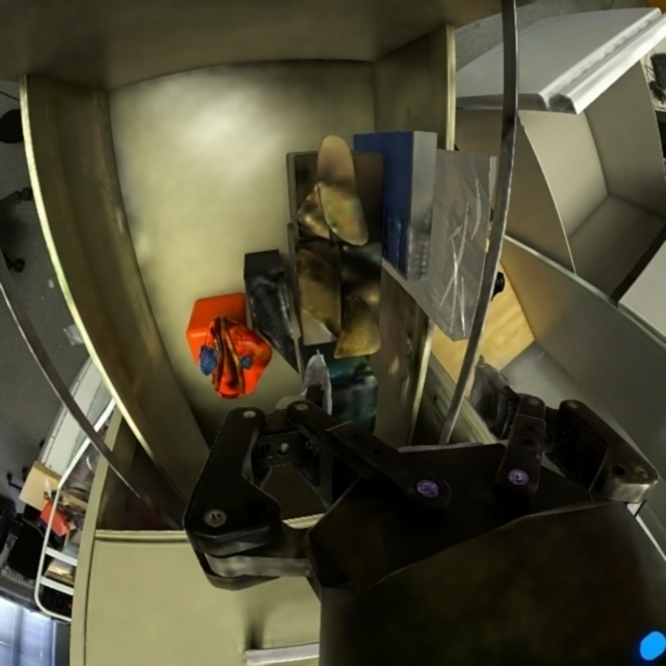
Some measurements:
From where this photo was taken, how far away is the spot at pixel (174, 540) in cm? Reply in plain English. The depth is 19.3 cm.
Say which is nearer to the lens: the spot at pixel (182, 223) or the grey translucent packet located at (452, 264). Reply in plain English. The grey translucent packet located at (452, 264) is closer to the camera.
depth of the black packet located at (275, 321)
[cm] Reply in plain English. 32.9 cm.
From the camera's point of view, which is nearer: the spot at pixel (119, 378) or the spot at pixel (529, 503)? Reply in plain English. The nearer one is the spot at pixel (529, 503).
I want the one farther from the camera, the spot at pixel (340, 70) or the spot at pixel (563, 206). Reply in plain English. The spot at pixel (563, 206) is the farther one.
